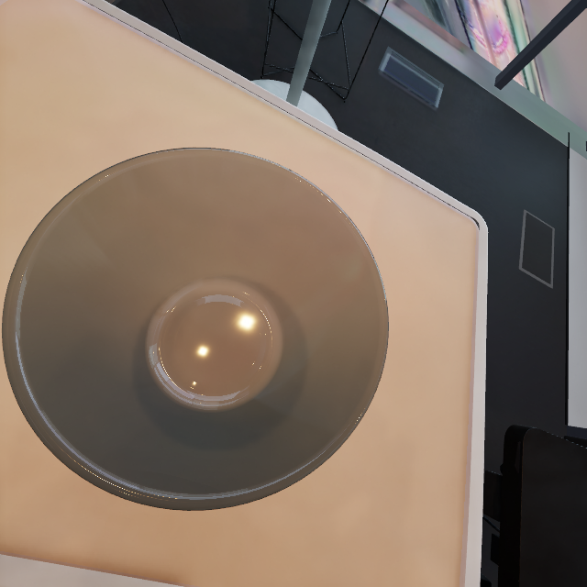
Q: How far away does the drinking glass at <219, 371> sit from the point where this was shot, in inches? Digits only.
A: 4.6
Q: How far is it from the surface at <373, 494> over to the drinking glass at <219, 371>, in inches? Digits only.
A: 3.8
Q: Say the depth of the surface at <59, 127>. I need it in inches. Digits only.
A: 5.4
Q: depth of the surface at <249, 94>
I need it in inches. Digits only.
A: 7.3
Q: Say which is more distant from the camera: the surface at <239, 573> or the surface at <373, 494>.
A: surface at <373, 494>
Q: So how far away from us is the surface at <306, 563> in this picture, in inches? Digits only.
A: 4.5
